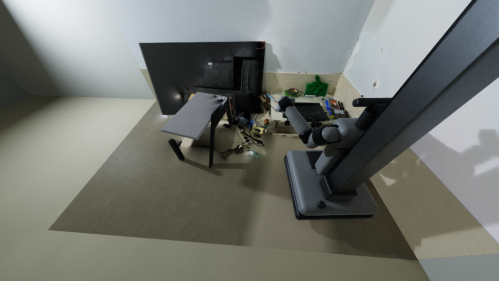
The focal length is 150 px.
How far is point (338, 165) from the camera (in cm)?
83.0
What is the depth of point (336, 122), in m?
0.76
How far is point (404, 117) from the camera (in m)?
0.47
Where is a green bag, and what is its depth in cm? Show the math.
Pixel: (317, 87)
Endpoints: (306, 83), (327, 88)
Span in the image = √((327 − 306)² + (88 − 83)²) = 22 px
Actual span ≈ 24.0 cm
Distance = focal length × actual span / span in the image = 150 × 24.0 / 22 = 163.6 cm
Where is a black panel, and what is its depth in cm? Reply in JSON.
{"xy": [239, 97], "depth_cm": 162.8}
